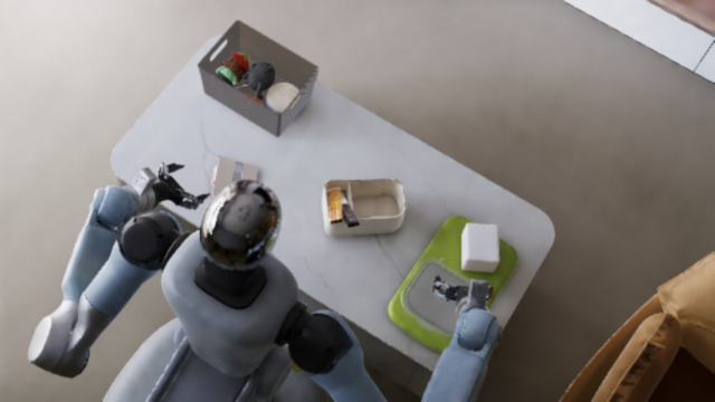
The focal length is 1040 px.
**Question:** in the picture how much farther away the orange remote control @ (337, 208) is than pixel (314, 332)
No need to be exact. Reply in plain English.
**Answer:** 0.7 m, approximately.

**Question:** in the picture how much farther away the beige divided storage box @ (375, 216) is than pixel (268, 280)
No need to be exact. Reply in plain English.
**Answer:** 0.7 m, approximately.

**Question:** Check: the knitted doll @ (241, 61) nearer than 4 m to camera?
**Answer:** yes

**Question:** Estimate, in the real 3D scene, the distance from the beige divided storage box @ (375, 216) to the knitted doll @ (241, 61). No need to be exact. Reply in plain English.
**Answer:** 0.6 m or so.

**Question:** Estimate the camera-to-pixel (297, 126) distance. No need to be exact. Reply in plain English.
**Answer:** Around 3.0 m.

